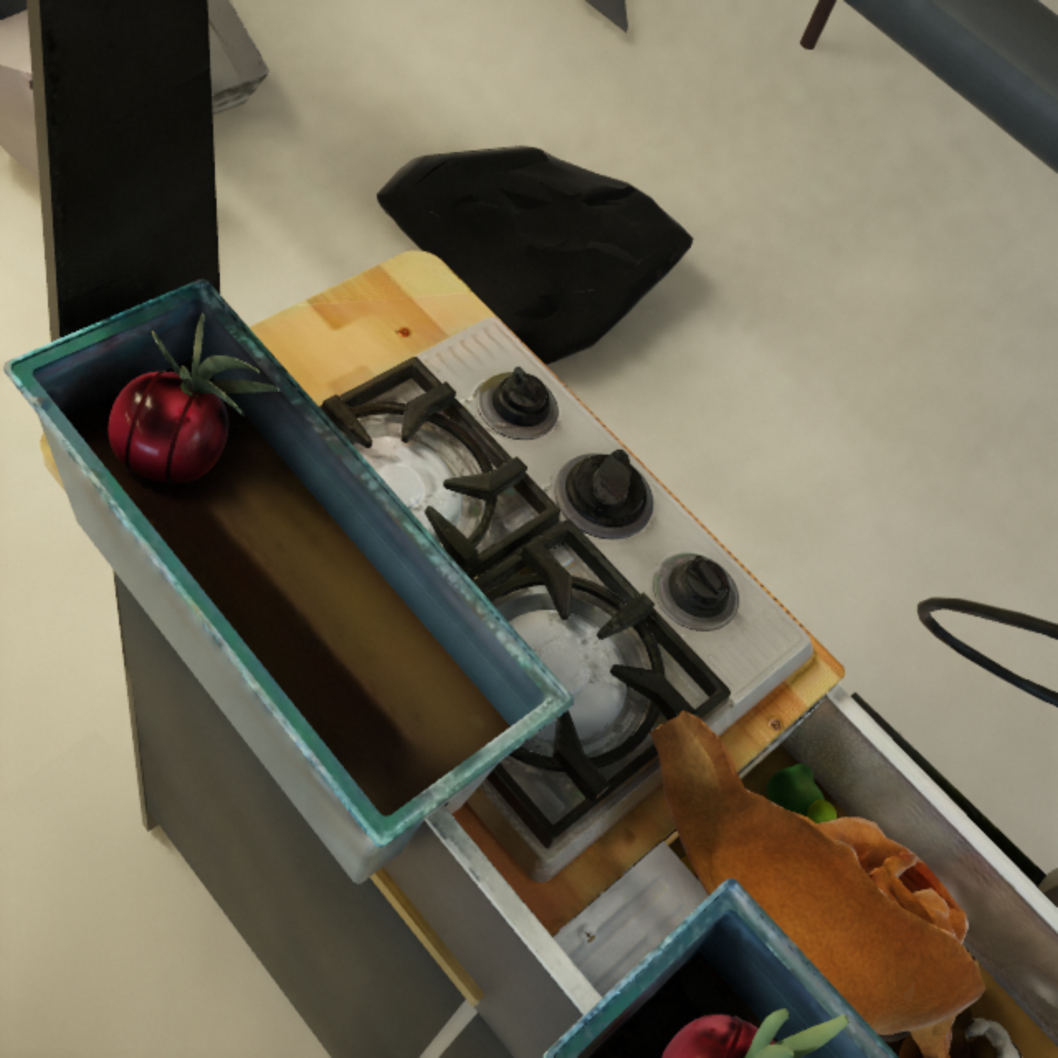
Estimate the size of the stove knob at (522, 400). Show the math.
Physical size ~ 3.6 cm
Edge pixels: (502, 380), (543, 421)
Size in pixels = sqrt((543 - 502)**2 + (421 - 380)**2) = 58 px
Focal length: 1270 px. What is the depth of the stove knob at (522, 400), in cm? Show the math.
Depth = focal length * physical size / size in pixels = 1270 * 3.6 / 58 = 78.8 cm
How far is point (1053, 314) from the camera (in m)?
1.835
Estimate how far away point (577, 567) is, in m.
0.731
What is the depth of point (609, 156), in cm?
181.4
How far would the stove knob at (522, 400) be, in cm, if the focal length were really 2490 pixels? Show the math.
Depth = focal length * physical size / size in pixels = 2490 * 3.6 / 58 = 154.6 cm
